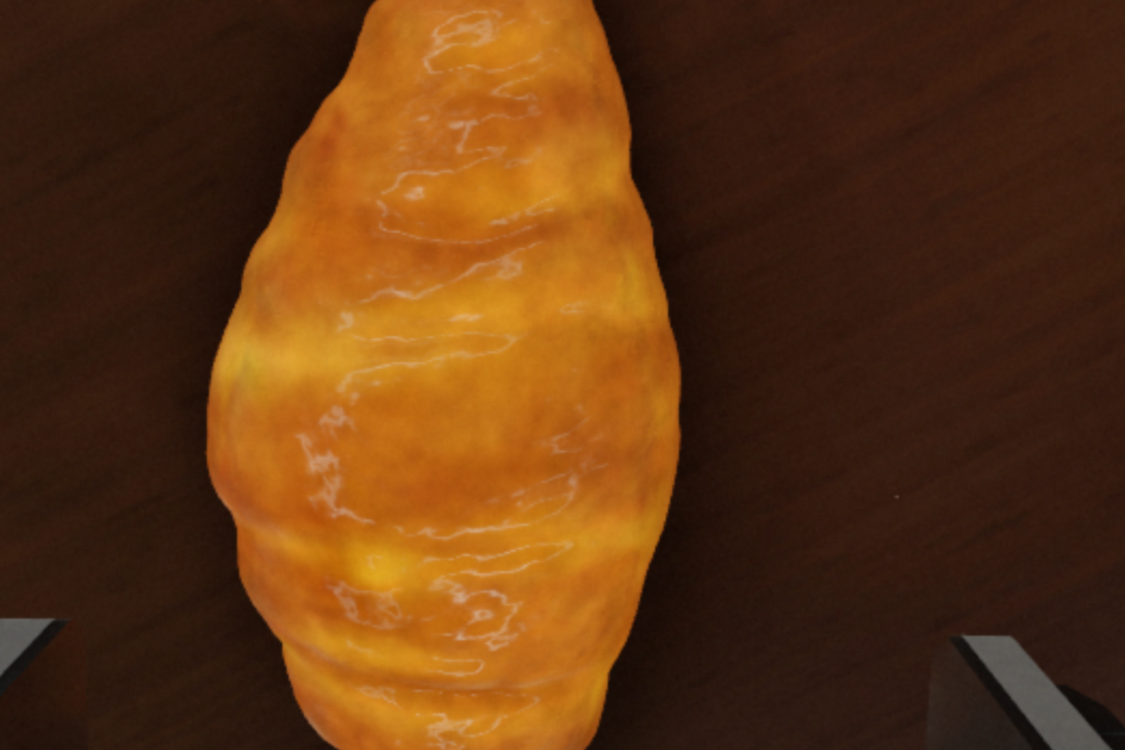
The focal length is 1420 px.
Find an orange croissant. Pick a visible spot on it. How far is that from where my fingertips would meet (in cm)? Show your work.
Where the fingertips would meet: pixel (514, 693), depth: about 15.0 cm
Orange croissant: pixel (509, 367), depth: about 19.3 cm
Ahead = object depth - fingertip depth = 19.3 - 15.0 = 4.3 cm
Right of the fingertips: about -0.3 cm
Down from the fingertips: about -3.4 cm
Total distance = sqrt(ahead^2 + right^2 + down^2) = sqrt(4.3^2 + (-0.3)^2 + (-3.4)^2) = 5.5 cm
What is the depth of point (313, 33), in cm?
22.5
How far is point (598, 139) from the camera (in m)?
0.205
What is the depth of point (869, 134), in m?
0.238
